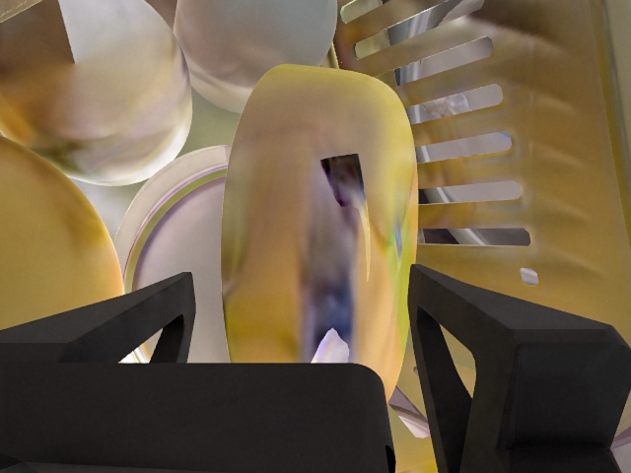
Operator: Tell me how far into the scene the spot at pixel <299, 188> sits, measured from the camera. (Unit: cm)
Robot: It's 16.0 cm away.
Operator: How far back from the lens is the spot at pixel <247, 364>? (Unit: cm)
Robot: I'd estimate 8.5 cm.
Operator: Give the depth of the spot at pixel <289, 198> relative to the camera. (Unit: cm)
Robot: Roughly 15.9 cm.
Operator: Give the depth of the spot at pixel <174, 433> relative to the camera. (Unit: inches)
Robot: Roughly 3.0 in.
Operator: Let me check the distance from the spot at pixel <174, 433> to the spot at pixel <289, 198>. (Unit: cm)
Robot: Roughly 9.2 cm in a straight line.
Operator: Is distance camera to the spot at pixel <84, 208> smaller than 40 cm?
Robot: yep
